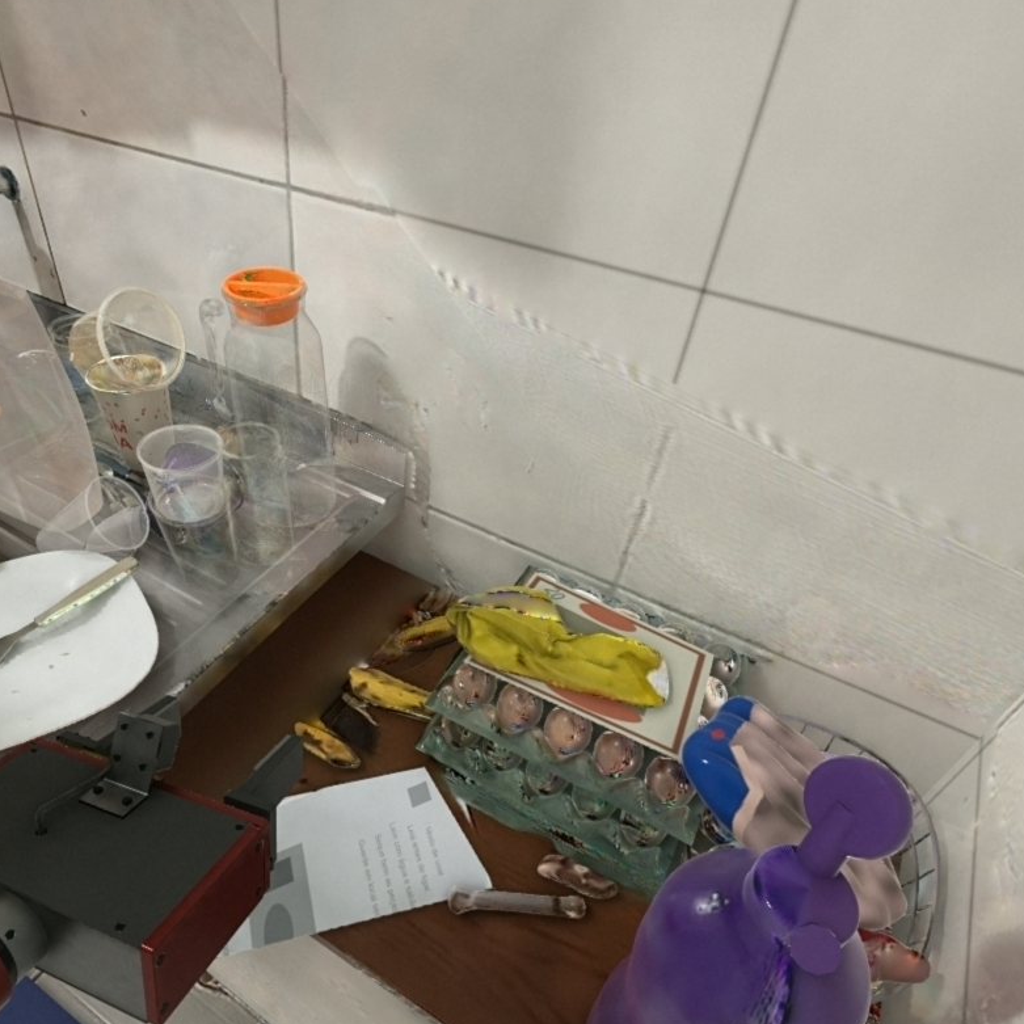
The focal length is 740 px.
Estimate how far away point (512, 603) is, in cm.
70.4
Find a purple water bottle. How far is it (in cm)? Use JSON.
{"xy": [679, 1022], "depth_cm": 38.8}
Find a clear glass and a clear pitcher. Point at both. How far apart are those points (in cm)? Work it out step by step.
Clear glass: pixel (206, 548), depth ≈ 68.9 cm
Clear pitcher: pixel (266, 363), depth ≈ 67.8 cm
Gap in the image plane ≈ 17.8 cm
Depth gap = 68.9 - 67.8 = 1.1 cm
Total distance = √(gap in the image plane² + depth gap²) = √(17.8² + 1.1²) = 17.8 cm
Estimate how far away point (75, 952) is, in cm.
30.7
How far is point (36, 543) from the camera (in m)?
0.779
